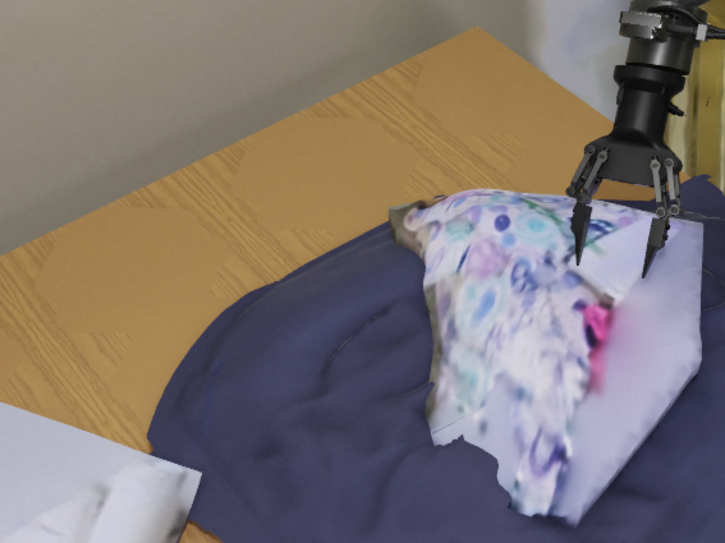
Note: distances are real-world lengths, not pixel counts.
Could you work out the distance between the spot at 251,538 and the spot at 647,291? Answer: 0.5 m
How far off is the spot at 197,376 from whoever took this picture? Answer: 1.8 m
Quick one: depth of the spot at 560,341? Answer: 1.6 m
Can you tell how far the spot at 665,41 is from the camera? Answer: 1.6 m
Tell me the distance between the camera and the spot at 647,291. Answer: 1.7 m
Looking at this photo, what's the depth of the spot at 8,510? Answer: 1.6 m
